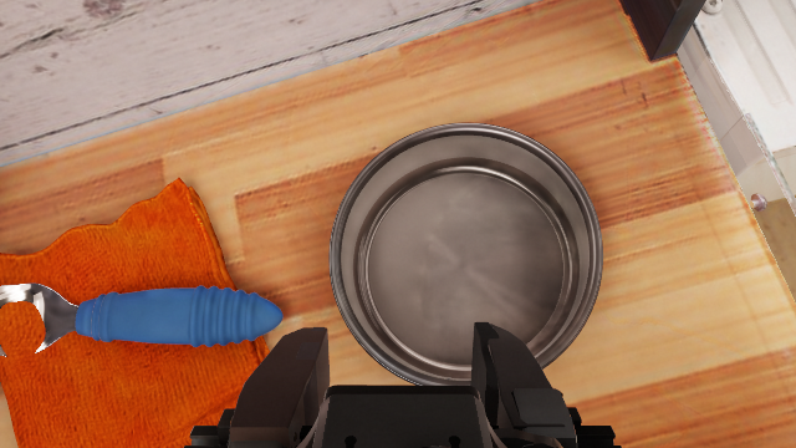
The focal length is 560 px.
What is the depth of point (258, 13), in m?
0.22
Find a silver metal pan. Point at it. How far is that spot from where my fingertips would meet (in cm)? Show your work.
Where the fingertips would meet: pixel (400, 352), depth: about 17.1 cm
Silver metal pan: pixel (419, 224), depth: about 23.5 cm
Ahead = object depth - fingertip depth = 23.5 - 17.1 = 6.4 cm
Right of the fingertips: about 0.8 cm
Down from the fingertips: about -3.9 cm
Distance = sqrt(ahead^2 + right^2 + down^2) = sqrt(6.4^2 + 0.8^2 + (-3.9)^2) = 7.5 cm
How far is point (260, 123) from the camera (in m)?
0.26
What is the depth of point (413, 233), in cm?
23.4
